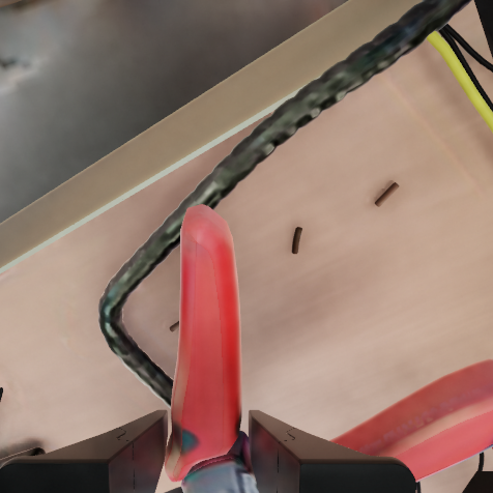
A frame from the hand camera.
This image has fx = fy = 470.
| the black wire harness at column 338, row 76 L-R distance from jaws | 5cm to the right |
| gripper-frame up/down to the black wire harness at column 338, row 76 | 13cm up |
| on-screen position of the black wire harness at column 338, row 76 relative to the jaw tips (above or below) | above |
